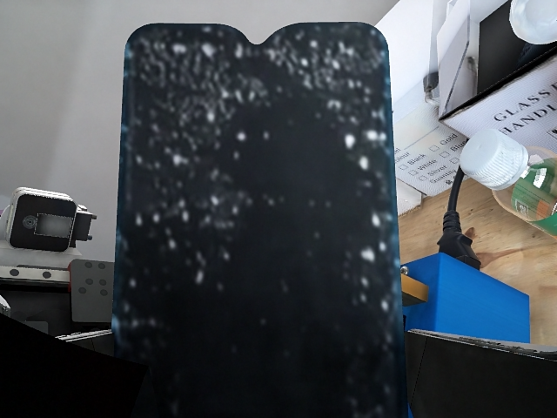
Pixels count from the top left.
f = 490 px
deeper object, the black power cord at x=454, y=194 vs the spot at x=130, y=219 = black power cord at x=454, y=194
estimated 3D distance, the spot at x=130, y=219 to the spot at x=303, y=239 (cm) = 4.5
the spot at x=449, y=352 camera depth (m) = 0.094
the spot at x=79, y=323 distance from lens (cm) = 32.1
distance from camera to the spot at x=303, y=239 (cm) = 12.5
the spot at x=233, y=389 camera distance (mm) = 118
